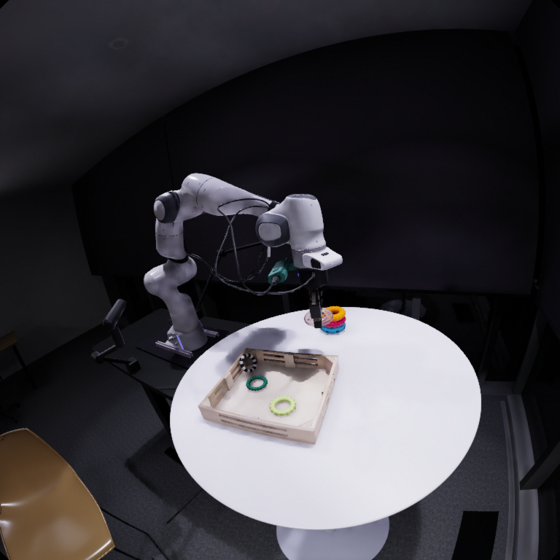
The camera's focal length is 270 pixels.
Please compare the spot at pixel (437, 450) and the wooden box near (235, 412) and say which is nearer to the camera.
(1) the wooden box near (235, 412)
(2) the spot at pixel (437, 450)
(2) the spot at pixel (437, 450)
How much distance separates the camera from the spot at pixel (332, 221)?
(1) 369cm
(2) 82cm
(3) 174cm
(3) 174cm
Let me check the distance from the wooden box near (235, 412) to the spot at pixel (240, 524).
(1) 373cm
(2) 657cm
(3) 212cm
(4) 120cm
(4) 120cm
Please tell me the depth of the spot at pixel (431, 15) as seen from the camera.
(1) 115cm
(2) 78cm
(2) 78cm
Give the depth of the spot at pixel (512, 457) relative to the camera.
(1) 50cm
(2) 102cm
(2) 102cm
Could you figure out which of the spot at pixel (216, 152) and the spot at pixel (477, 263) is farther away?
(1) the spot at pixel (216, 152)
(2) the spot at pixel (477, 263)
(1) the spot at pixel (216, 152)
